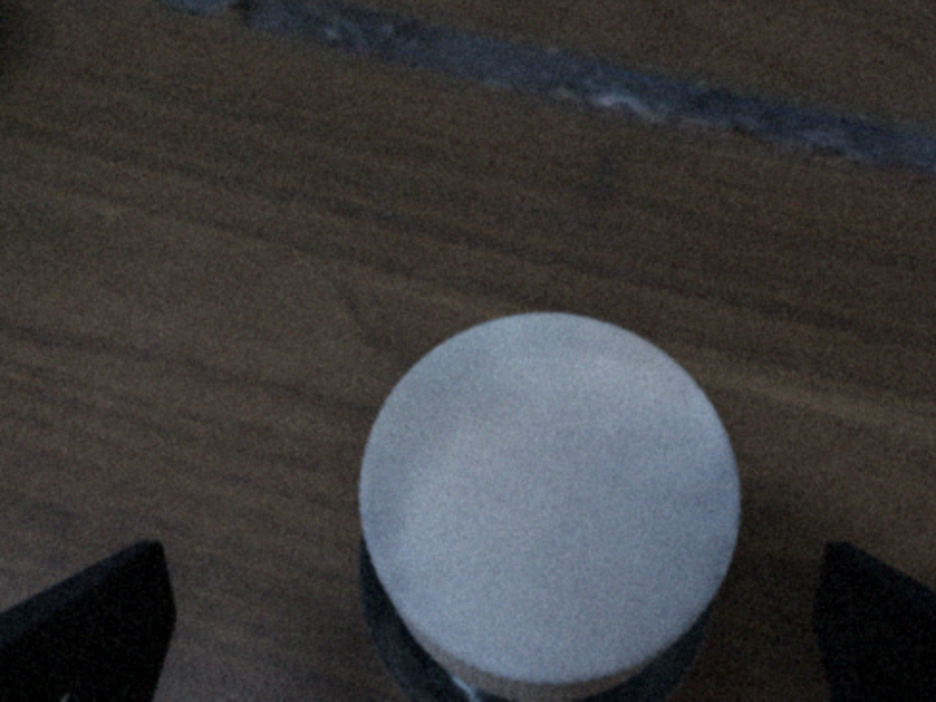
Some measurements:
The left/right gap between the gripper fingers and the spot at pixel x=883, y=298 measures 0.087 m to the right.
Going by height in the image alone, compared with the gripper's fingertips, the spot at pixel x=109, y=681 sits lower.
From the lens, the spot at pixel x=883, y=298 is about 0.186 m away.
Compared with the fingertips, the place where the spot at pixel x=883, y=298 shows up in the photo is higher.
